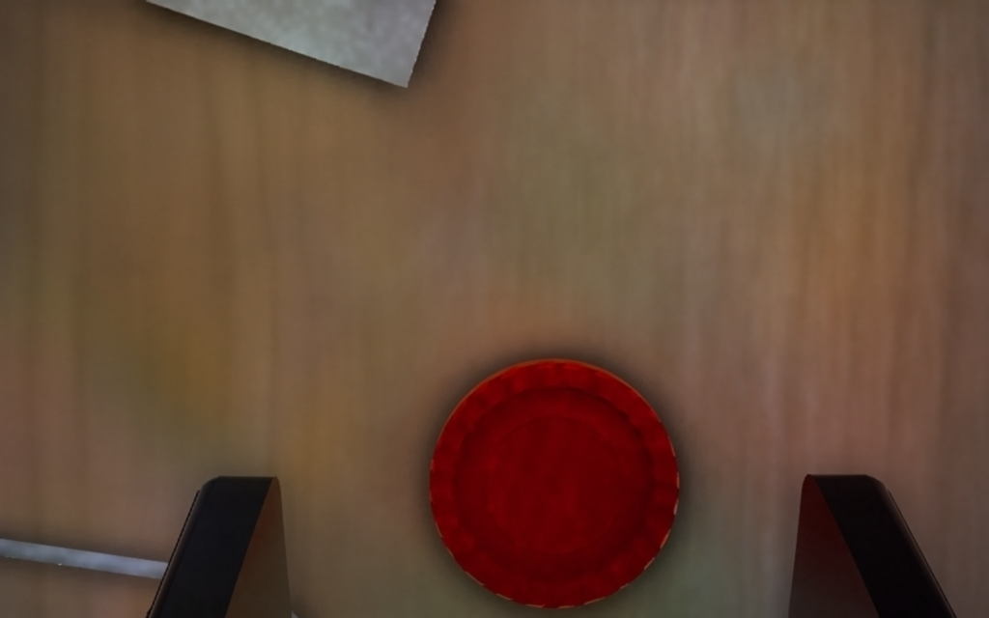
how far is the hand from the spot at pixel column 779, row 490 at the finger tips 5cm
What is the two-direction offset between the gripper axis and the thin grey wire? 6cm to the left, then 2cm down
TCP to the spot at pixel column 818, row 74, side/vertical/depth components? 4cm to the right, then 4cm up, then 5cm forward
Relative to where the hand is now, is the spot at pixel column 757, row 43 left or right? Right
Determine the axial distance between the fingertips and the spot at pixel column 757, row 43. 5cm
How far are the tips of the gripper jaws from the red disc? 3cm
